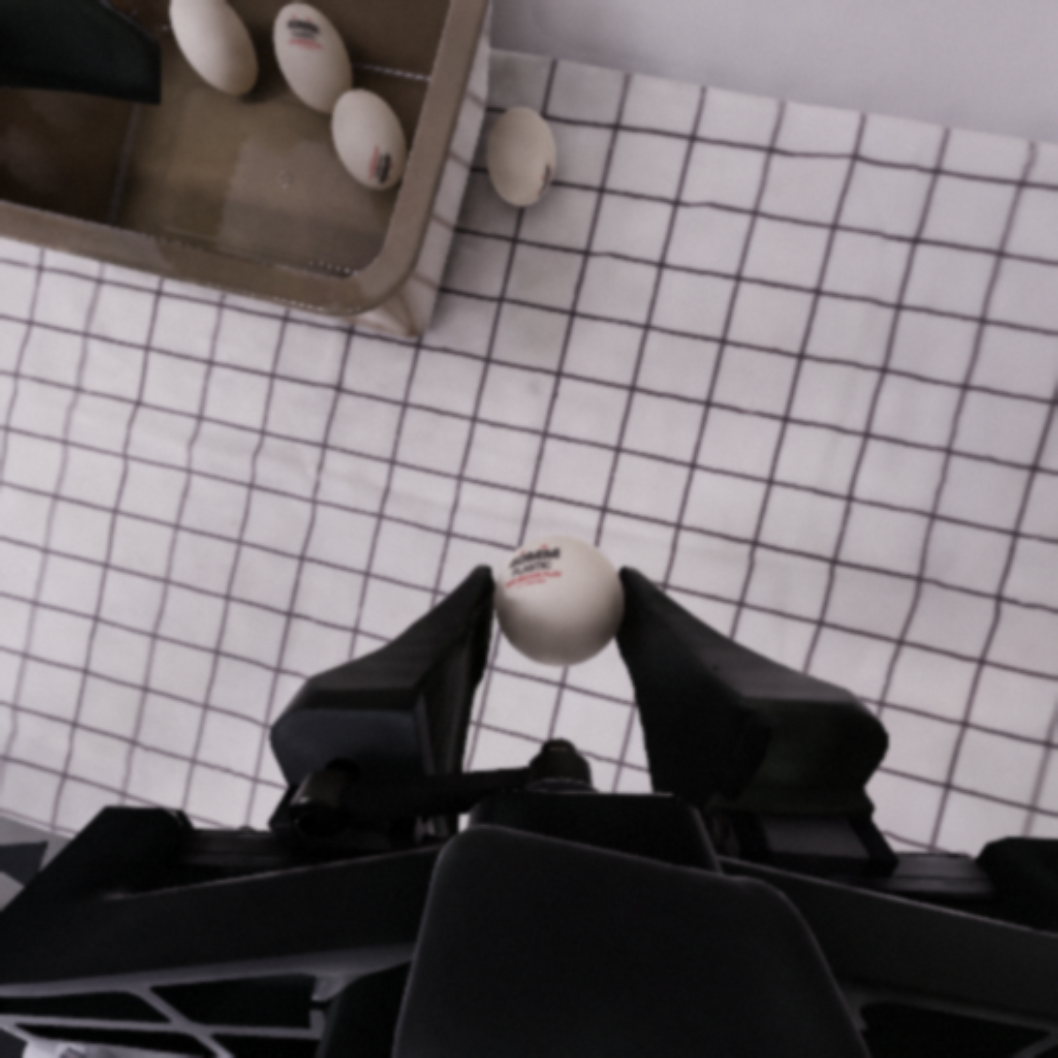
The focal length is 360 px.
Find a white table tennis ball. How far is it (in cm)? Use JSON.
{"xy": [544, 594], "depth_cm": 9.5}
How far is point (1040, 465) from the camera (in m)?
0.212
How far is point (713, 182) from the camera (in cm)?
22.2
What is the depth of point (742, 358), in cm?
22.3
